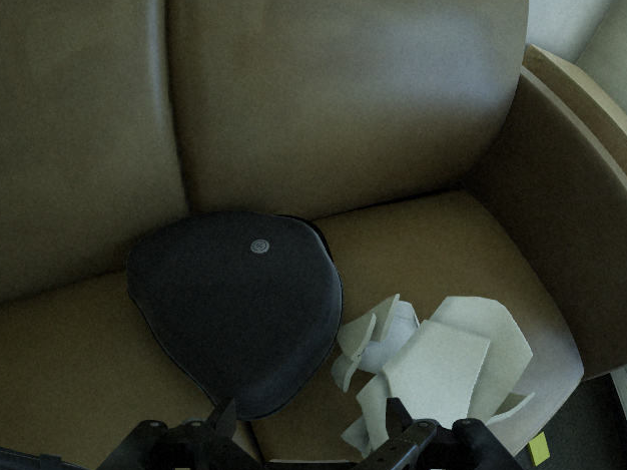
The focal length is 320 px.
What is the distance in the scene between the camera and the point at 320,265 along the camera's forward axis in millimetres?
340

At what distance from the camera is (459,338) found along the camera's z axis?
24.6cm

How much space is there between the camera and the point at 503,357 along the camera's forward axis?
25.2 cm

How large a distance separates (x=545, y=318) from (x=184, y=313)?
0.574 metres

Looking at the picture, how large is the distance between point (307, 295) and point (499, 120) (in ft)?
1.584

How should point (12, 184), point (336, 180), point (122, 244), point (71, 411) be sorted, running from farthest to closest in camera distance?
point (336, 180), point (122, 244), point (71, 411), point (12, 184)

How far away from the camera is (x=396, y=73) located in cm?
33.0

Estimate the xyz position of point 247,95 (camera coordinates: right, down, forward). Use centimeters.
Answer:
(-6.5, -13.9, 29.2)

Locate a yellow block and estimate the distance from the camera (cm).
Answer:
(538,449), 68.0 cm

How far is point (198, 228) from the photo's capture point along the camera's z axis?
0.373 metres

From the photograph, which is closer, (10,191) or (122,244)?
(10,191)

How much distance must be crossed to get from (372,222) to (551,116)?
1.300 ft

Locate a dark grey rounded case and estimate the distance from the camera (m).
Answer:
(247, 314), 0.286 m

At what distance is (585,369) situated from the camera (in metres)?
0.437

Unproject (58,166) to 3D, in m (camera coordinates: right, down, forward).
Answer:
(-0.255, -0.068, 0.242)

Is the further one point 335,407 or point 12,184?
point 335,407

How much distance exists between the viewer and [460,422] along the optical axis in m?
0.111

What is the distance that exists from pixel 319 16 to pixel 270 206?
260mm

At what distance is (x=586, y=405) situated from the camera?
79.4 cm
